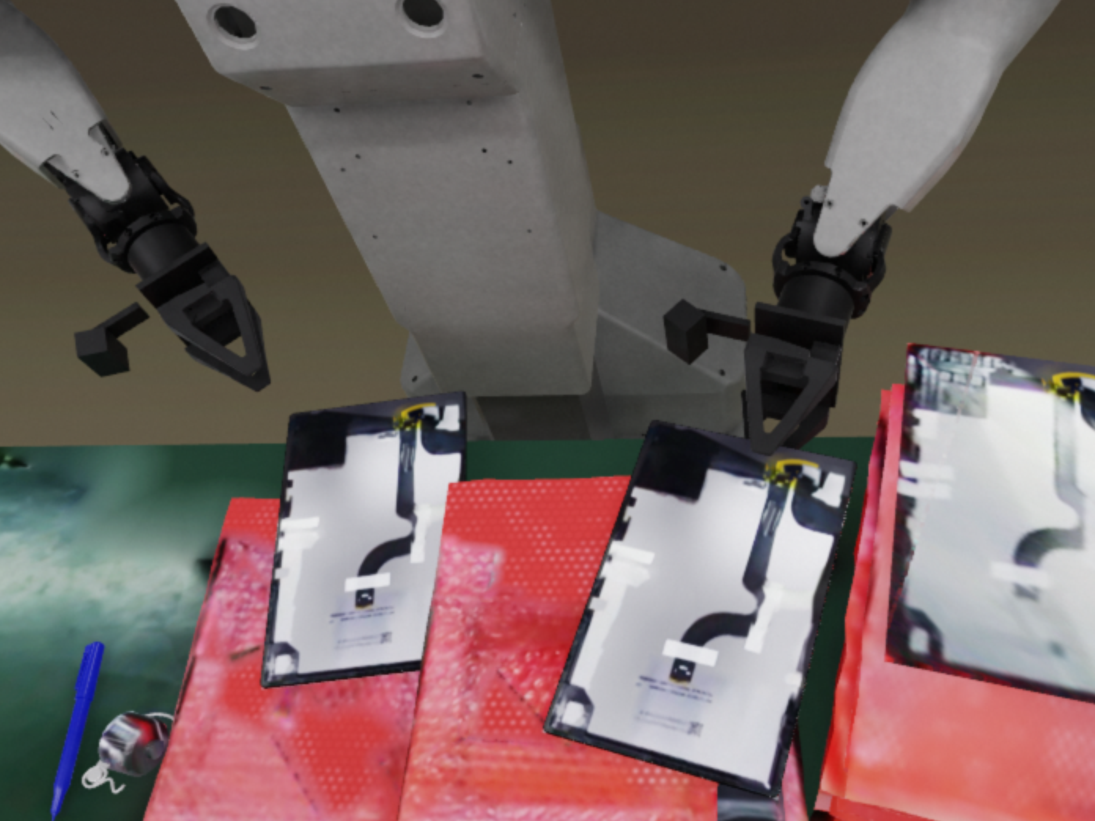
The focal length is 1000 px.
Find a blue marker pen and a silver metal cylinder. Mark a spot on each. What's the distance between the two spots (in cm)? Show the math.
Blue marker pen: pixel (93, 650), depth ≈ 79.0 cm
Silver metal cylinder: pixel (137, 754), depth ≈ 72.2 cm
Offset in the image plane ≈ 9.4 cm
Depth offset = 79.0 - 72.2 = 6.8 cm
Straight-line distance = √(offset in the image plane² + depth offset²) = √(9.4² + 6.8²) = 11.6 cm
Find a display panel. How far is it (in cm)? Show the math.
Pixel: (686, 595)
Edges: (594, 578), (817, 631)
Size in the image = √((817 - 594)² + (631 - 578)²) = 229 px
Real size ≈ 15.3 cm
Distance from the camera = focal length × real size / size in the image = 1000 × 15.3 / 229 = 66.8 cm
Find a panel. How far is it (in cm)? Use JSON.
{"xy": [1076, 592], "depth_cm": 61.1}
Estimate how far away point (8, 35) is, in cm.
80.6
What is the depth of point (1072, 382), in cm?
68.2
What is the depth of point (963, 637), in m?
0.605
